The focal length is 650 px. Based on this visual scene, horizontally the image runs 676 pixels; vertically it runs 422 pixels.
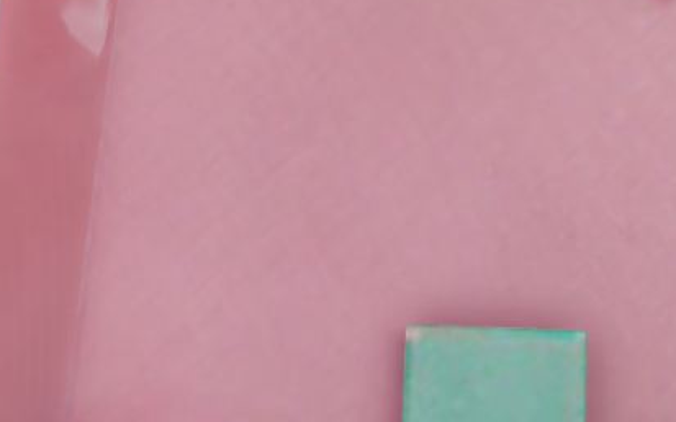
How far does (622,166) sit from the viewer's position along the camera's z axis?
11.1 centimetres

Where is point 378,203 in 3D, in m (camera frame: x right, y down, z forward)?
(0.009, -0.001, 0.120)

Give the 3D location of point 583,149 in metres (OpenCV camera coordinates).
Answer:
(0.045, -0.011, 0.113)

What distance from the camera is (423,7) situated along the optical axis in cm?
12.4

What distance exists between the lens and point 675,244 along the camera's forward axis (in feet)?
0.350

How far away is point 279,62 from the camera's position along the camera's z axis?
12.8 centimetres

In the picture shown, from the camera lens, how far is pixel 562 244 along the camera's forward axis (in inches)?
4.37

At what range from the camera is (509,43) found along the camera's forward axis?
11.9 cm

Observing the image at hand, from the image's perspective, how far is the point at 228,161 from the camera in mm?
127

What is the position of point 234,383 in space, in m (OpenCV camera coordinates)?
(-0.017, 0.031, 0.120)

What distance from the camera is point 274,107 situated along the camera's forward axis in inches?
5.00

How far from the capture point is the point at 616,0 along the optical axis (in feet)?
0.381
